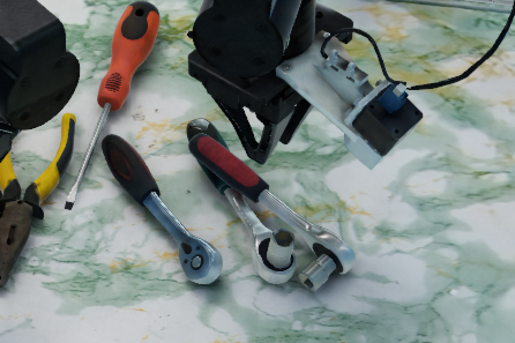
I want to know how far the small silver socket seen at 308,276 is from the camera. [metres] 1.39
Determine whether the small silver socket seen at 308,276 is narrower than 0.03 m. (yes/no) Yes
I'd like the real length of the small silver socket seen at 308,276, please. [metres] 0.03
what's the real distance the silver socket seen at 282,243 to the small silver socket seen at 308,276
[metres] 0.03
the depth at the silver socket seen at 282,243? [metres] 1.39
